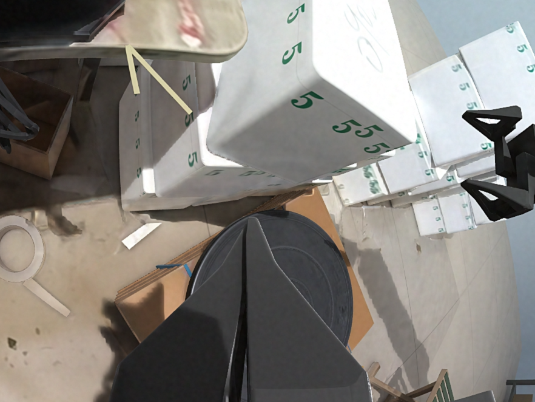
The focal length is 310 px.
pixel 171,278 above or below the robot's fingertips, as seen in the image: Below.
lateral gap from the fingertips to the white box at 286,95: Right: 2.0 cm.
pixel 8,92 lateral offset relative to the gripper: Left: 15.3 cm.
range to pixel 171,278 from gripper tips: 39.7 cm.
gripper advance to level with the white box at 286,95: 14.7 cm.
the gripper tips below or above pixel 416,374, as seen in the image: Above.
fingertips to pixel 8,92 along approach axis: 6.2 cm.
